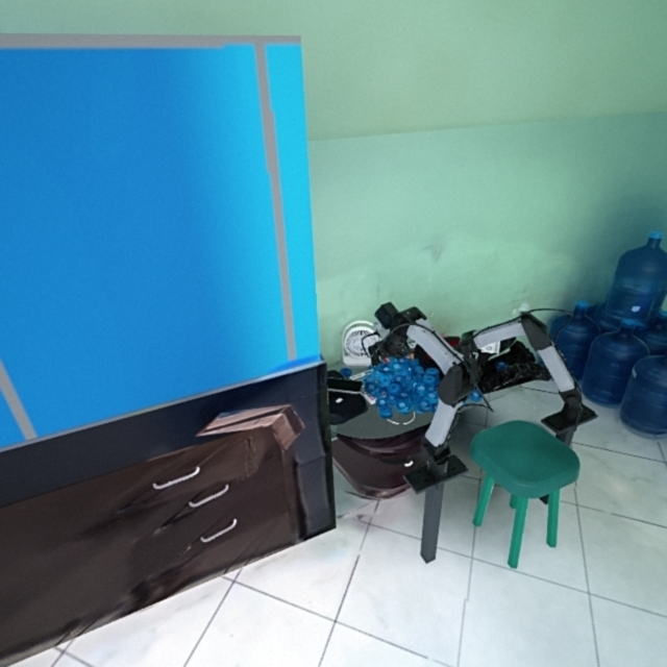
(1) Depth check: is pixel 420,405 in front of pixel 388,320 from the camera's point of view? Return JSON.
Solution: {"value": false}
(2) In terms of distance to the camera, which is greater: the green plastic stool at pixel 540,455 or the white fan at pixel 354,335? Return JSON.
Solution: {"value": "white fan"}
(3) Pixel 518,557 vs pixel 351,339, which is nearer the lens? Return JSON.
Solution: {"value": "pixel 518,557"}
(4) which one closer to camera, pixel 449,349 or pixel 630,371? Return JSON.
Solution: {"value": "pixel 449,349"}
